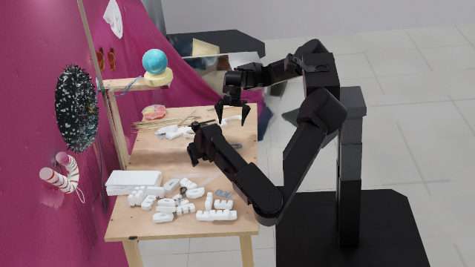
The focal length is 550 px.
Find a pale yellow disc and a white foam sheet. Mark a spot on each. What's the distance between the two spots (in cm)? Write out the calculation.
Pale yellow disc: at (148, 76), depth ~ 195.4 cm
White foam sheet: at (122, 177), depth ~ 203.8 cm
Difference in the image plane ~ 38.2 cm
Depth difference = 203.8 - 195.4 = 8.4 cm
Total distance = sqrt(difference in the image plane**2 + depth difference**2) = sqrt(38.2**2 + 8.4**2) = 39.1 cm
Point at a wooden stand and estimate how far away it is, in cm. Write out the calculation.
Location: (116, 130)
Edges: (98, 85), (132, 77)
Apparent size = sqrt((132 - 98)**2 + (85 - 77)**2) = 35 px
Physical size ~ 13.3 cm
Depth = focal length * physical size / apparent size = 550 * 13.3 / 35 = 209.0 cm
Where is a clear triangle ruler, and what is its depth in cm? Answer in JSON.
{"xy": [214, 176], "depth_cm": 206.0}
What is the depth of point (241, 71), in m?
2.084
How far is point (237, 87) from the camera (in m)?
2.079
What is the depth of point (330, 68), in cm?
190.8
